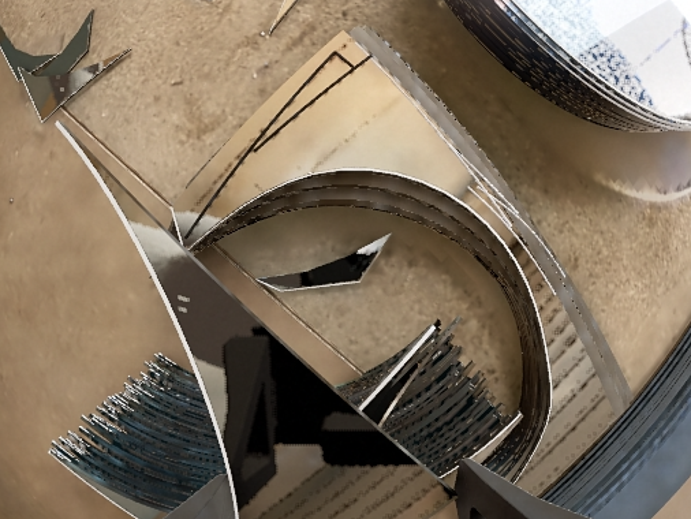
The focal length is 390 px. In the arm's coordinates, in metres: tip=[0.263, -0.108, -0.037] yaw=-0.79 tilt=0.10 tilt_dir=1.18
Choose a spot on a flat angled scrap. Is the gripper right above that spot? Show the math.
Flat angled scrap: at (21, 58)
Where the gripper would land: (344, 439)
Offset right in the picture ≈ -0.278 m
Offset up in the picture ≈ 0.255 m
Picture right, in the arm's axes = (cos(yaw), sin(yaw)) = (cos(-0.79), sin(-0.79)) = (0.704, -0.710)
Picture up, in the arm's axes = (-sin(yaw), cos(yaw)) = (0.710, 0.704)
Move = offset right · picture right + offset up · picture up = -0.278 · (0.704, -0.710) + 0.255 · (0.710, 0.704) = (-0.015, 0.377) m
Target = tip + move = (0.263, -0.108) + (-0.015, 0.377) = (0.248, 0.269) m
Length of the move = √((-0.015)² + 0.377²) = 0.377 m
Lined up (within 0.02 m)? 0.377 ≥ 0.02, so no
